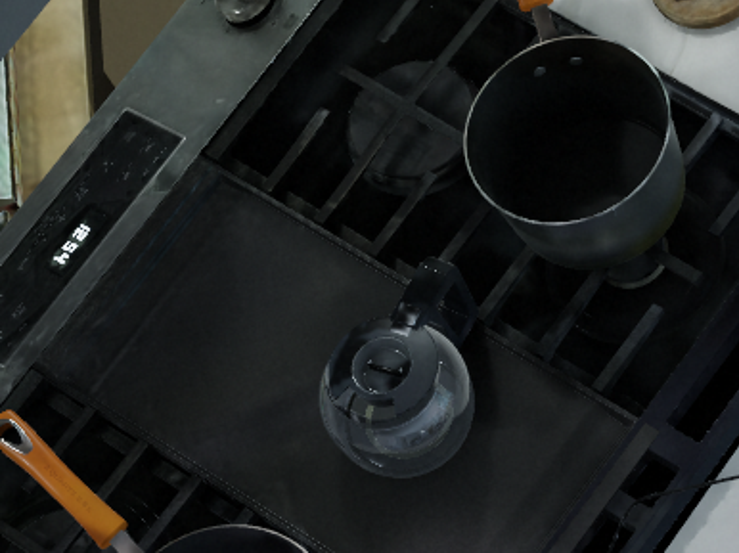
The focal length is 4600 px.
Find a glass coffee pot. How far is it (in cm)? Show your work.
Location: (408, 368)
Endpoints: (364, 321), (468, 431)
Size in the image = sqrt((468 - 364)^2 + (431 - 321)^2) = 151 px
Real size: about 12.2 cm
Depth = focal length * real size / size in the image = 4600 * 12.2 / 151 = 371.7 cm
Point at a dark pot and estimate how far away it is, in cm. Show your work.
Location: (558, 161)
Endpoints: (463, 150), (610, 40)
Size in the image = sqrt((610 - 463)^2 + (150 - 40)^2) = 184 px
Real size: about 14.9 cm
Depth = focal length * real size / size in the image = 4600 * 14.9 / 184 = 372.5 cm
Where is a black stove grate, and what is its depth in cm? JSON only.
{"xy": [326, 221], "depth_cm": 383.2}
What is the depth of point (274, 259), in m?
3.827
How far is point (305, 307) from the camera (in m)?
3.799
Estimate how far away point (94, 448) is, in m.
3.834
